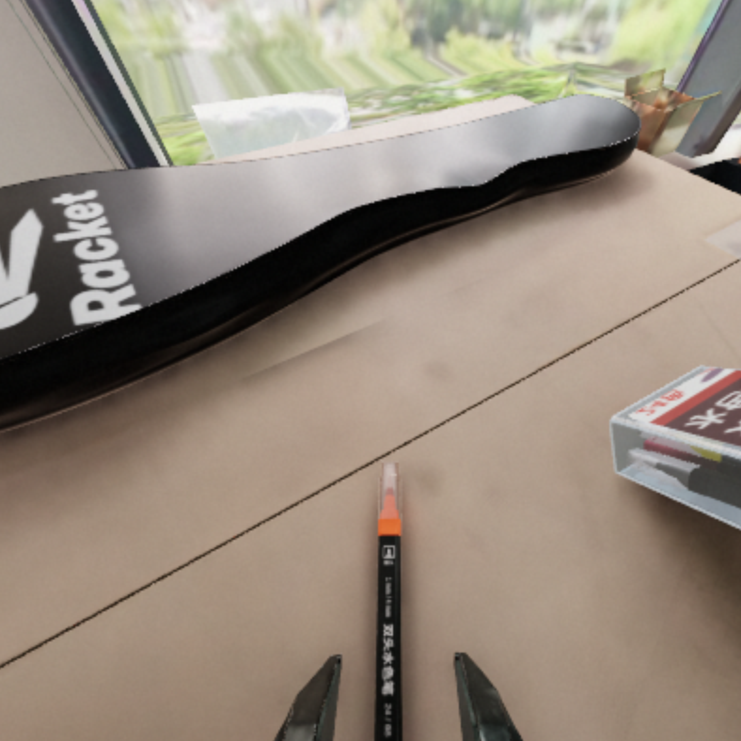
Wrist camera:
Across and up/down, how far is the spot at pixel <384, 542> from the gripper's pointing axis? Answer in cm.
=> 0.6 cm left, 1.0 cm up
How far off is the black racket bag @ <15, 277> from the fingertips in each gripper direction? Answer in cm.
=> 21.2 cm left, 12.6 cm up, 11.6 cm forward
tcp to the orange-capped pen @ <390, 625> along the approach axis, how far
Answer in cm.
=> 2.2 cm
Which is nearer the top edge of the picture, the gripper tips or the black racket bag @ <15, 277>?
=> the black racket bag @ <15, 277>
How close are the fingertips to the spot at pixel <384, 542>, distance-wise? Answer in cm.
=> 4.7 cm
